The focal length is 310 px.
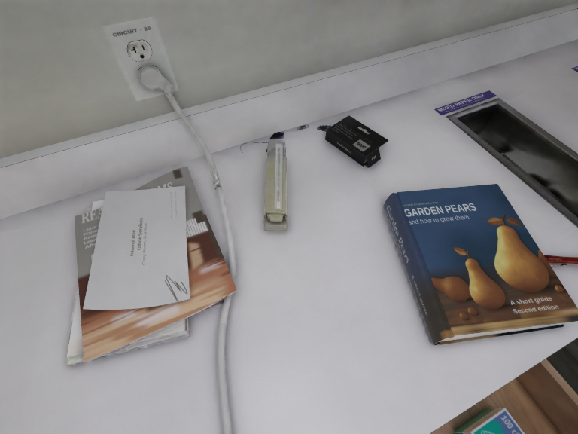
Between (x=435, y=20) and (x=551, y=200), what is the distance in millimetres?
442

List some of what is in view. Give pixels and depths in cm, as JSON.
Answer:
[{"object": "power cable", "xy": [232, 262], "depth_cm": 48.8}, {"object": "white envelope", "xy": [132, 272], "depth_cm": 46.8}, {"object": "magazine", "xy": [115, 334], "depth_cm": 41.7}, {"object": "hardcover book", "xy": [508, 281], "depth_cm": 44.1}, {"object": "red pen", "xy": [551, 261], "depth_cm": 49.4}, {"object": "booklet", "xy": [146, 343], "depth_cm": 42.6}]

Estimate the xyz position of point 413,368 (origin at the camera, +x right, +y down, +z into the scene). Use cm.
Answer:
(16.8, 20.3, 41.6)

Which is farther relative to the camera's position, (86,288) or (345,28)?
(345,28)

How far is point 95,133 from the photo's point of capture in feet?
1.764

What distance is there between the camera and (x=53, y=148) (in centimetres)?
51.8

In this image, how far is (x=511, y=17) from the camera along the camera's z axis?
0.767 m

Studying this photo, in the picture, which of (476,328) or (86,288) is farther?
(86,288)

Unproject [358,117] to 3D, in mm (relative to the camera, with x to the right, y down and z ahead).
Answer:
(161, -229, 717)

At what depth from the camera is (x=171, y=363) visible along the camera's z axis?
1.381 ft

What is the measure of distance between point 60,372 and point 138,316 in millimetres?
120

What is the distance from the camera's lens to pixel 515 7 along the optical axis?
2.450 feet

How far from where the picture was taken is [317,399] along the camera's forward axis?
396mm

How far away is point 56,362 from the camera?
0.423 metres

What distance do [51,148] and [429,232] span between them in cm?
63.4

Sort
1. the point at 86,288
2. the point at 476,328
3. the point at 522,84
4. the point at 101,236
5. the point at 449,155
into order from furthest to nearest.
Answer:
the point at 522,84, the point at 449,155, the point at 101,236, the point at 86,288, the point at 476,328

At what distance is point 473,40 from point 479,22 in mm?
42

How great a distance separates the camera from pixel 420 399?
0.395 meters
